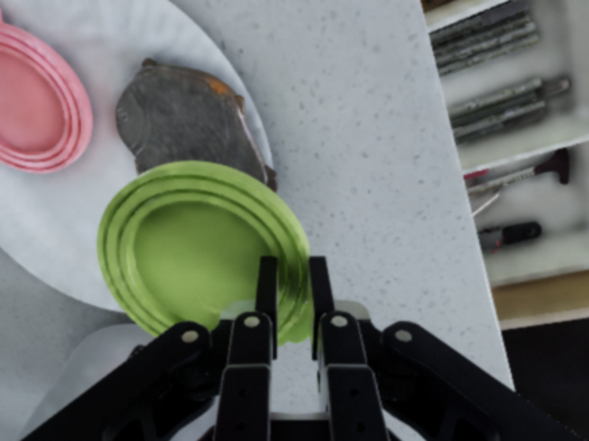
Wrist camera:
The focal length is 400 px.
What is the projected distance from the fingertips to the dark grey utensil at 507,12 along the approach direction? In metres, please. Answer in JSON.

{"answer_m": 0.200}

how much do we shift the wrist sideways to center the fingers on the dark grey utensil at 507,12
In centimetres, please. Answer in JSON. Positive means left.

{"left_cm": -16.5}

